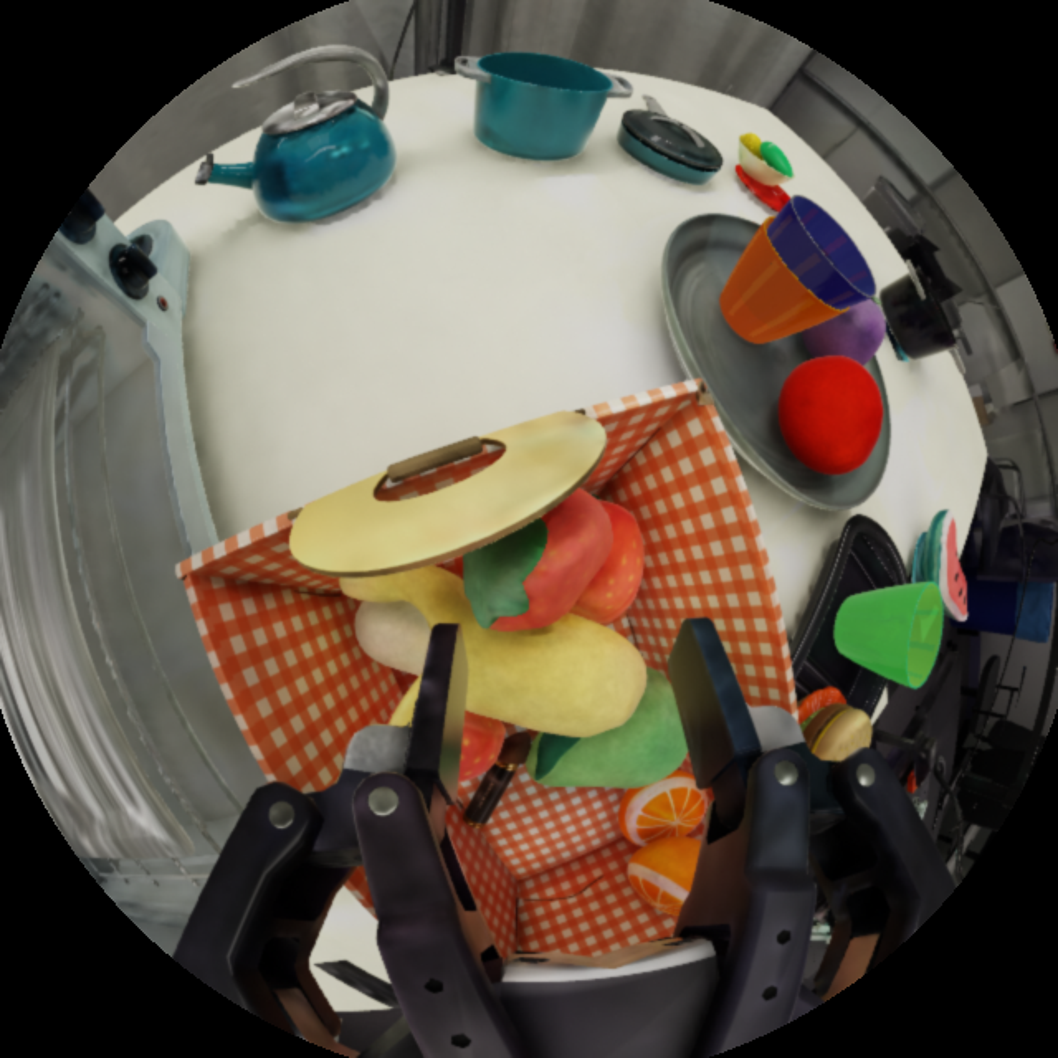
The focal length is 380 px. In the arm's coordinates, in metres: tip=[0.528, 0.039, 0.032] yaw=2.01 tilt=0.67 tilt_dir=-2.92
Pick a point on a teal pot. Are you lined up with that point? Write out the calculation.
Teal pot: at (513, 119)
Going straight down, the gripper lands at: (552, 623)
Offset right in the image ≈ -0.013 m
Offset up in the image ≈ 0.352 m
Image right, in the arm's axes = (cos(yaw), sin(yaw)) = (cos(2.01), sin(2.01)) = (-0.425, 0.905)
Image up, in the arm's axes = (-sin(yaw), cos(yaw)) = (-0.905, -0.425)
Move = offset right · image right + offset up · image up = -0.013 · (-0.425, 0.905) + 0.352 · (-0.905, -0.425) = (-0.313, -0.161) m
Goal = tip + move = (0.528, 0.039) + (-0.313, -0.161) = (0.215, -0.122) m
Distance to move = √((-0.313)² + (-0.161)²) = 0.352 m
Lined up (within 0.02 m)? 0.352 ≥ 0.02, so no
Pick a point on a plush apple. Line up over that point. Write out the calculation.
Plush apple: at (834, 442)
Going straight down, the gripper lands at: (552, 623)
Offset right in the image ≈ 0.181 m
Offset up in the image ≈ 0.085 m
Image right, in the arm's axes = (cos(yaw), sin(yaw)) = (cos(2.01), sin(2.01)) = (-0.425, 0.905)
Image up, in the arm's axes = (-sin(yaw), cos(yaw)) = (-0.905, -0.425)
Move = offset right · image right + offset up · image up = 0.181 · (-0.425, 0.905) + 0.085 · (-0.905, -0.425) = (-0.154, 0.128) m
Goal = tip + move = (0.528, 0.039) + (-0.154, 0.128) = (0.374, 0.167) m
Distance to move = √((-0.154)² + 0.128²) = 0.200 m
Lined up already (within 0.02 m)? 0.200 ≥ 0.02, so no
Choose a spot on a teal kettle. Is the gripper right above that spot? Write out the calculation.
Teal kettle: at (333, 164)
Going straight down, the gripper lands at: (552, 623)
Offset right in the image ≈ -0.133 m
Offset up in the image ≈ 0.276 m
Image right, in the arm's axes = (cos(yaw), sin(yaw)) = (cos(2.01), sin(2.01)) = (-0.425, 0.905)
Image up, in the arm's axes = (-sin(yaw), cos(yaw)) = (-0.905, -0.425)
Move = offset right · image right + offset up · image up = -0.133 · (-0.425, 0.905) + 0.276 · (-0.905, -0.425) = (-0.193, -0.238) m
Goal = tip + move = (0.528, 0.039) + (-0.193, -0.238) = (0.335, -0.199) m
Distance to move = √((-0.193)² + (-0.238)²) = 0.306 m
Lined up (within 0.02 m)? 0.306 ≥ 0.02, so no
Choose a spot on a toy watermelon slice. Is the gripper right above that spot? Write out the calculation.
Toy watermelon slice: at (938, 536)
Going straight down, the gripper lands at: (552, 623)
Offset right in the image ≈ 0.431 m
Offset up in the image ≈ 0.030 m
Image right, in the arm's axes = (cos(yaw), sin(yaw)) = (cos(2.01), sin(2.01)) = (-0.425, 0.905)
Image up, in the arm's axes = (-sin(yaw), cos(yaw)) = (-0.905, -0.425)
Move = offset right · image right + offset up · image up = 0.431 · (-0.425, 0.905) + 0.030 · (-0.905, -0.425) = (-0.210, 0.377) m
Goal = tip + move = (0.528, 0.039) + (-0.210, 0.377) = (0.318, 0.416) m
Distance to move = √((-0.210)² + 0.377²) = 0.432 m
Lined up (within 0.02 m)? 0.432 ≥ 0.02, so no
